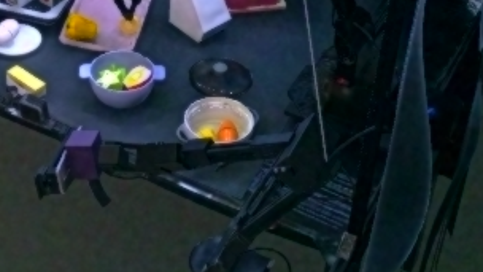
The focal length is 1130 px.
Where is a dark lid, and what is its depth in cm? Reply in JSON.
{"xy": [221, 77], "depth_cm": 209.7}
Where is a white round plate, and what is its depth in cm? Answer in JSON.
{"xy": [30, 40], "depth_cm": 220.3}
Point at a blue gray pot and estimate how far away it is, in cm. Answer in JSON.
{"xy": [119, 59], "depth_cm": 210.5}
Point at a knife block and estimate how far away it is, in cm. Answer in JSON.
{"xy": [196, 8], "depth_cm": 216.3}
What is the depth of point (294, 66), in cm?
214.7
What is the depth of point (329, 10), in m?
2.29
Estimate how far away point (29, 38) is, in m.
2.21
